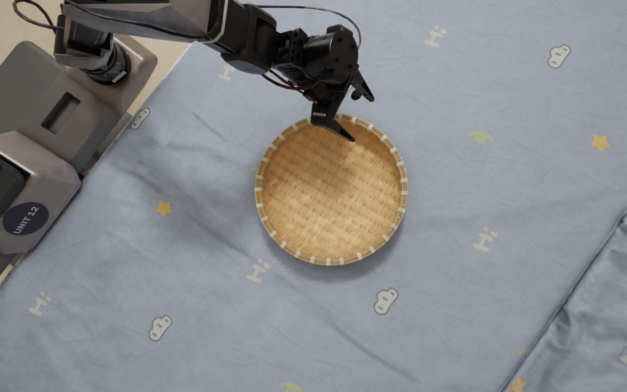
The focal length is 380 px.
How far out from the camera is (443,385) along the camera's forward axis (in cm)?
71.2

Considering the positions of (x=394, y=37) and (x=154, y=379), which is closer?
(x=154, y=379)

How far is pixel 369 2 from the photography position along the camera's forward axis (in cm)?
83.1

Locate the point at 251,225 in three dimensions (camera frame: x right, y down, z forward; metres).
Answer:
(-0.128, 0.061, 0.784)

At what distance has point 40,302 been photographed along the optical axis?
0.80m

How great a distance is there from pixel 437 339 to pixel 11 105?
1.28 metres

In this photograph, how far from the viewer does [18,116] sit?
1.09m

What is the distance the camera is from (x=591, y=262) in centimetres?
71.4

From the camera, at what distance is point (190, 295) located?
2.540 ft

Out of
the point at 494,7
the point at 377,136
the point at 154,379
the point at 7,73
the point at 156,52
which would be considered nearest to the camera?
the point at 377,136

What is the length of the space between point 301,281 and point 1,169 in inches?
23.08

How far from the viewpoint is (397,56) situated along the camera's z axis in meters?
0.81

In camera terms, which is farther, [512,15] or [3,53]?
[3,53]

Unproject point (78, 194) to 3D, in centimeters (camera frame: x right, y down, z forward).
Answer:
(-51.0, -0.4, 83.1)

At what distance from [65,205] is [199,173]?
308 mm

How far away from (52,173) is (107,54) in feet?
1.08

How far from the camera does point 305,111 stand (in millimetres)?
809
